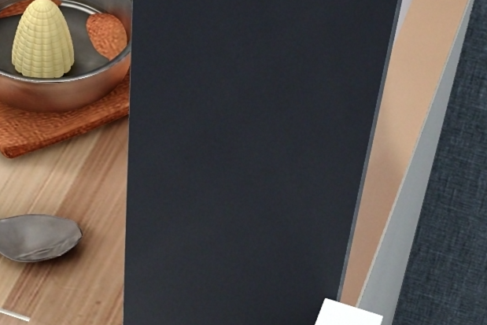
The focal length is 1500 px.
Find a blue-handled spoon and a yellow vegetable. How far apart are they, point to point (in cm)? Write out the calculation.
Blue-handled spoon: pixel (41, 228), depth ≈ 70.2 cm
Yellow vegetable: pixel (39, 51), depth ≈ 74.5 cm
Offset in the image plane ≈ 8.7 cm
Depth offset = 74.5 − 70.2 = 4.3 cm
Distance = √(offset in the image plane² + depth offset²) = √(8.7² + 4.3²) = 9.7 cm
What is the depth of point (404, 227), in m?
0.882
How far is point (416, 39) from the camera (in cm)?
80.2
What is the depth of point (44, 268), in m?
0.690
